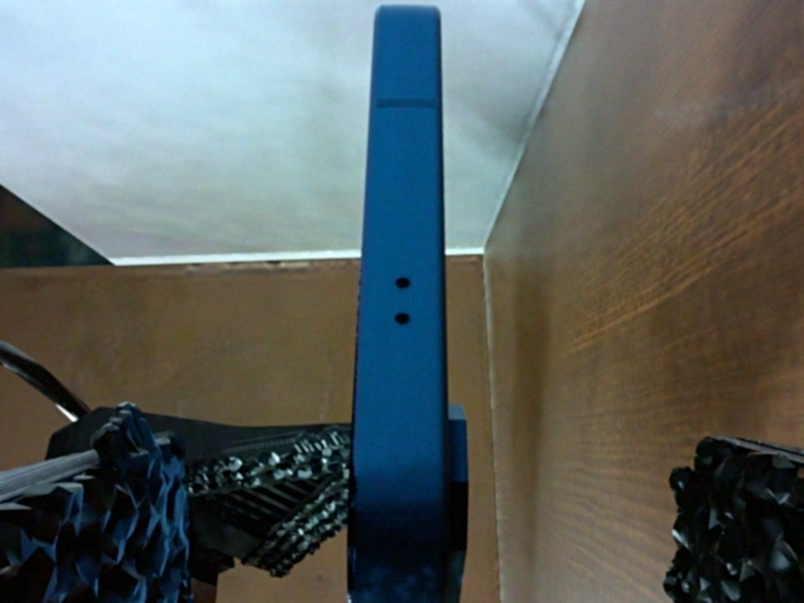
How far must the arm move sideways so the gripper is aligned with the point at (613, 246), in m?
Answer: right: 0.081 m
How far must the arm move sideways so the gripper is aligned with the point at (620, 531), in m?
Answer: right: 0.084 m
How far must the arm move sideways so the gripper is aligned with the point at (612, 356), in m?
Answer: right: 0.082 m
